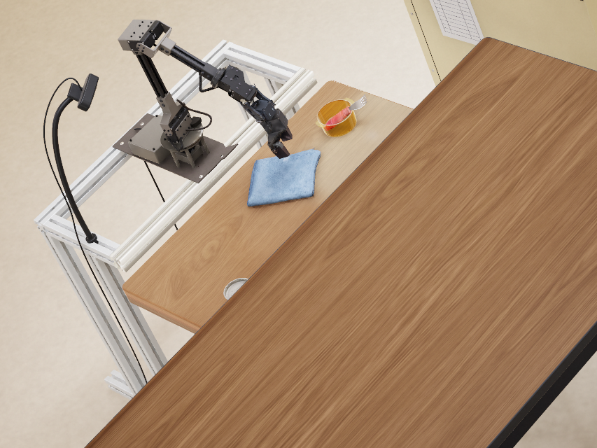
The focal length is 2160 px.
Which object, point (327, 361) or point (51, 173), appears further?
point (51, 173)

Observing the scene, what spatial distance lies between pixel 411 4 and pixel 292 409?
1518mm

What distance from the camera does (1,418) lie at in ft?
18.026

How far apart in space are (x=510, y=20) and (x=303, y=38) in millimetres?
1248

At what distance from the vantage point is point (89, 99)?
4.596 meters

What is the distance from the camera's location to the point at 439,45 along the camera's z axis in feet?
17.602

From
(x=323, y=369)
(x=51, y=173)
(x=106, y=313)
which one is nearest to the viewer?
(x=323, y=369)

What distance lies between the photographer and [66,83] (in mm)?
6433

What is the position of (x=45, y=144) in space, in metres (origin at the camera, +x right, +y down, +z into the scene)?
(-0.549, -0.172, 4.679)

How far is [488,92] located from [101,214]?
166.2 centimetres

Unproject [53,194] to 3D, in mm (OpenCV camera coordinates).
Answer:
(-689, -82, 6075)

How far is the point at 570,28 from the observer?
4.919 m

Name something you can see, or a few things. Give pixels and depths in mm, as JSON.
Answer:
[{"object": "red fork", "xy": [359, 103], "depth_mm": 4814}, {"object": "blue folded towel", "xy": [272, 172], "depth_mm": 4797}]

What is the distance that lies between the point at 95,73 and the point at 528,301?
2.586 meters

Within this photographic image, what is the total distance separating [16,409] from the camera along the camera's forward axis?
18.038ft

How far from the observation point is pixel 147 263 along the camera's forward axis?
15.541ft

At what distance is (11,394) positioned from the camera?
5545mm

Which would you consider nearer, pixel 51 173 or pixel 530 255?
pixel 530 255
